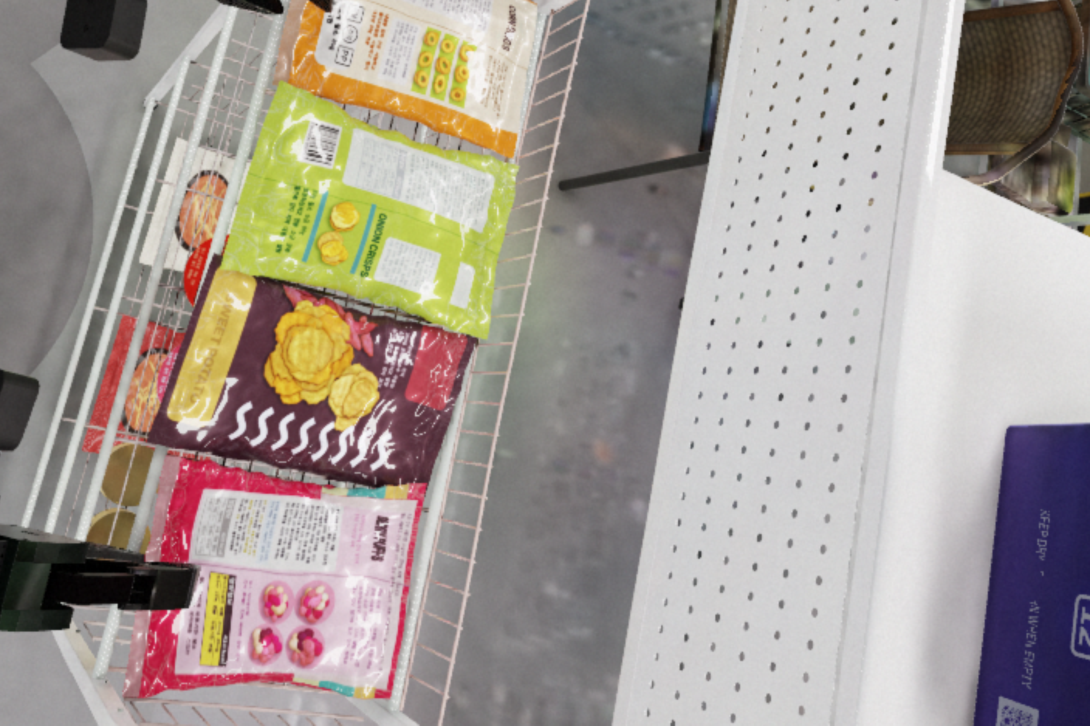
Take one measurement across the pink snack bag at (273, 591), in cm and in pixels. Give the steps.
Real size ~ 15.7 cm
Endpoints: (264, 682), (286, 479)
Apparent size = sqrt((286 - 264)**2 + (682 - 479)**2) = 204 px
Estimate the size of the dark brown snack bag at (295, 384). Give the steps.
Real size ~ 24.2 cm
Endpoints: (179, 347), (445, 433)
Apparent size = sqrt((445 - 179)**2 + (433 - 347)**2) = 280 px
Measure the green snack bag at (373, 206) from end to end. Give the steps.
Real size ~ 23.9 cm
Endpoints: (248, 173), (503, 241)
Apparent size = sqrt((503 - 248)**2 + (241 - 173)**2) = 264 px
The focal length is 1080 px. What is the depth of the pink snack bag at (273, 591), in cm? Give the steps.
Depth = focal length * real size / apparent size = 1080 * 15.7 / 204 = 83.1 cm
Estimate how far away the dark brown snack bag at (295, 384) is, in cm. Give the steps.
Depth = focal length * real size / apparent size = 1080 * 24.2 / 280 = 93.3 cm
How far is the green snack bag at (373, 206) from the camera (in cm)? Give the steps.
Depth = focal length * real size / apparent size = 1080 * 23.9 / 264 = 97.8 cm
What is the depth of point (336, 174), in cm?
91.2
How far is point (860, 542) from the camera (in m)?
0.549
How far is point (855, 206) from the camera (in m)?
0.622
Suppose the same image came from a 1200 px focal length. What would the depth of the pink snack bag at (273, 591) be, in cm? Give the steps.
Depth = focal length * real size / apparent size = 1200 * 15.7 / 204 = 92.4 cm
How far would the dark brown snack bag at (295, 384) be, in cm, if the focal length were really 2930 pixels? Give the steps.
Depth = focal length * real size / apparent size = 2930 * 24.2 / 280 = 253.2 cm
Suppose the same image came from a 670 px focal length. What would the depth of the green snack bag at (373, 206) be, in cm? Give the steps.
Depth = focal length * real size / apparent size = 670 * 23.9 / 264 = 60.7 cm
